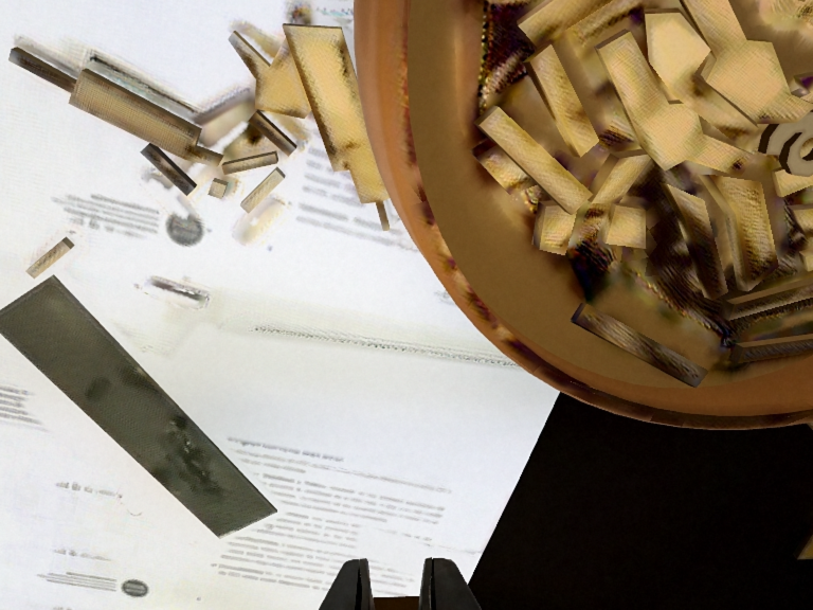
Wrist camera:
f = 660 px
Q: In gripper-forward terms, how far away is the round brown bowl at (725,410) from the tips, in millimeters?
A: The axial distance from the jaws to the round brown bowl at (725,410) is 52 mm.
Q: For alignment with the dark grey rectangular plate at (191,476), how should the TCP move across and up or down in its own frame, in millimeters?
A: To center the dark grey rectangular plate at (191,476) on the tool axis, the gripper moves 62 mm to the left and 53 mm down.
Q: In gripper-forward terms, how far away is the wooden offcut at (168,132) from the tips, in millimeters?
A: The axial distance from the jaws to the wooden offcut at (168,132) is 85 mm.
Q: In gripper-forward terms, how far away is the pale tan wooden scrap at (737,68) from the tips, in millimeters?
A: The axial distance from the jaws to the pale tan wooden scrap at (737,68) is 62 mm.
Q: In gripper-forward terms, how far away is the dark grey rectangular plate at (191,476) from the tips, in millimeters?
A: The axial distance from the jaws to the dark grey rectangular plate at (191,476) is 99 mm.
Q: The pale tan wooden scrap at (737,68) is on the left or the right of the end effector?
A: Relative to the gripper, the pale tan wooden scrap at (737,68) is on the right.
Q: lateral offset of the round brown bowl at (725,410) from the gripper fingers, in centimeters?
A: Measured sideways from the fingers, the position of the round brown bowl at (725,410) is 7.3 cm to the right.
